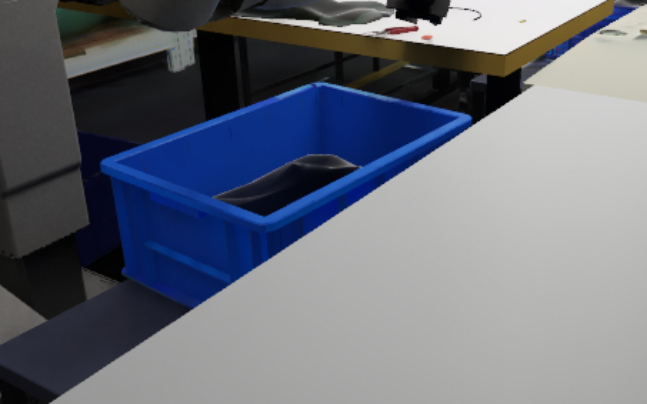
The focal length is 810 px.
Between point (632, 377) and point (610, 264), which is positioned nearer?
point (632, 377)

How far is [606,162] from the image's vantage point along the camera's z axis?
95.5 centimetres

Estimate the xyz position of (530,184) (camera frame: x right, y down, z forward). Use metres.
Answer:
(0.235, -0.019, 0.905)

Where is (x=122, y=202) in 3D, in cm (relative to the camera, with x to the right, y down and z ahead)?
(-29.1, 0.0, 119.9)

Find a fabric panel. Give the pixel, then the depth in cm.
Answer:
(326, 4), 163.1 cm

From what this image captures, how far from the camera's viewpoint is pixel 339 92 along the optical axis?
1.449 m

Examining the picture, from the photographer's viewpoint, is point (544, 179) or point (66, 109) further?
point (66, 109)

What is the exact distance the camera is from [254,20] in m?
1.602

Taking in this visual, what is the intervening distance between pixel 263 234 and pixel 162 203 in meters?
0.176

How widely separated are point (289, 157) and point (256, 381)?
34.63 inches

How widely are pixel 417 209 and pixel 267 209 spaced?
1.362 feet

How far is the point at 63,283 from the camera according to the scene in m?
1.498

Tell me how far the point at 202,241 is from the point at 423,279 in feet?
1.490

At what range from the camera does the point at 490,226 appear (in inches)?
32.19

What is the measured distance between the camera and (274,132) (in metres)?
1.420

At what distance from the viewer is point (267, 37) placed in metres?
1.599

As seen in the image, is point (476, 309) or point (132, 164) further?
point (132, 164)

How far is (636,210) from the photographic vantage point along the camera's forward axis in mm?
834
